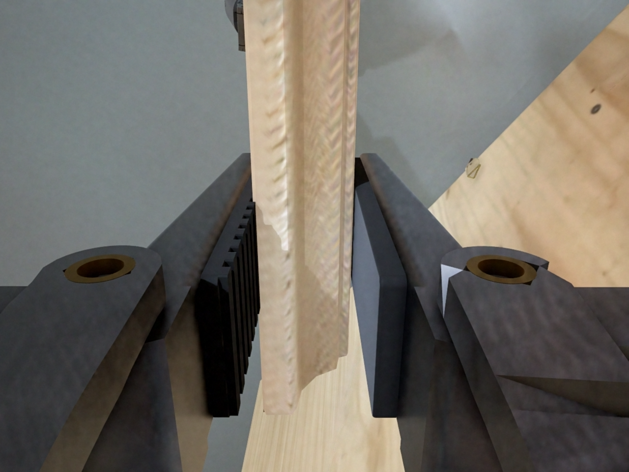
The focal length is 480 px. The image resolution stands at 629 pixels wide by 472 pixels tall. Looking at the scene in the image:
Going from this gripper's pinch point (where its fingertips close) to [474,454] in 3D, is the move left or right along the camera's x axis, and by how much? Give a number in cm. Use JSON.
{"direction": "right", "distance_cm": 1.6}

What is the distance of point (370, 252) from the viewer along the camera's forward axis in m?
0.063

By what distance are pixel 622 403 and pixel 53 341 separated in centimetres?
3.6

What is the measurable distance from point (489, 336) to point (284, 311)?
0.057m

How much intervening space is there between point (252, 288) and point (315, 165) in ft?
0.077

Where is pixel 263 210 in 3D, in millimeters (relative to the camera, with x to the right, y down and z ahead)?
(-8, -4, 80)

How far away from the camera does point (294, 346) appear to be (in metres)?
0.091

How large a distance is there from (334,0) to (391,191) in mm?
31

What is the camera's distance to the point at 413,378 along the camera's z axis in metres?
0.050

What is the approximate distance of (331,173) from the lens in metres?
0.084

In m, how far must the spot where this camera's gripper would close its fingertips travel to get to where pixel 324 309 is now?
0.030

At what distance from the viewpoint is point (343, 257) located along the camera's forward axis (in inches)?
3.64

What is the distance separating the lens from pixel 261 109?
0.074 metres

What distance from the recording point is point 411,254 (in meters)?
0.058

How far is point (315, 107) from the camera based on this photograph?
0.079 metres

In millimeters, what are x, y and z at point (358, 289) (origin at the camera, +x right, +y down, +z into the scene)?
(7, 9, 81)

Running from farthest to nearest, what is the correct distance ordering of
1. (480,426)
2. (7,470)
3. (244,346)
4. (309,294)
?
(309,294) → (244,346) → (480,426) → (7,470)

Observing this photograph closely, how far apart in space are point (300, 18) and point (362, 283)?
4.1 centimetres

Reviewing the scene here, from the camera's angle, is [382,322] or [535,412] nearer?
[535,412]

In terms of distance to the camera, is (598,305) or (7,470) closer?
(7,470)

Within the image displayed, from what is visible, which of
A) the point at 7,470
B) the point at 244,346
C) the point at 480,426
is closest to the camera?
the point at 7,470

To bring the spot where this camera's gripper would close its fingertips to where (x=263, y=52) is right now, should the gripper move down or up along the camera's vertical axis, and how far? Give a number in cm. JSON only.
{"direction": "up", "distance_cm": 1.9}

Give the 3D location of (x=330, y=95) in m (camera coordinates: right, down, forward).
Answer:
(0.003, -0.023, 0.079)

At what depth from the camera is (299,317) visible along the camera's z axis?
91 millimetres

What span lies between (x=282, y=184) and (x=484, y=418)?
0.177 ft

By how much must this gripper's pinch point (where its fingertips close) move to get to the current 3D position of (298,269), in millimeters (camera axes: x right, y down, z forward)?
(-2, 14, -27)

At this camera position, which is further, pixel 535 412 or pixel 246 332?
pixel 246 332
